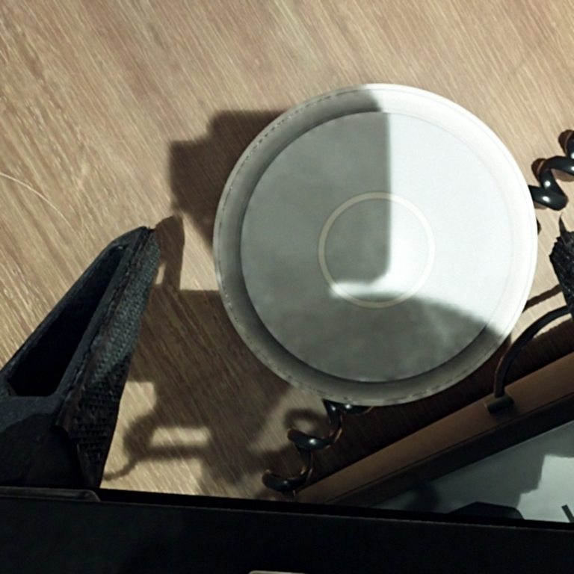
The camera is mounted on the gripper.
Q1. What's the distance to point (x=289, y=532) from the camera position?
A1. 5.3 cm

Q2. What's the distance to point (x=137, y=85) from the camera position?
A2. 16.8 cm

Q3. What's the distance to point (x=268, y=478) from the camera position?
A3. 16.7 cm

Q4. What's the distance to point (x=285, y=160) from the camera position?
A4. 10.9 cm

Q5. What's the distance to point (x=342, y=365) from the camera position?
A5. 11.3 cm

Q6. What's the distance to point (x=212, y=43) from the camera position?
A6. 16.5 cm

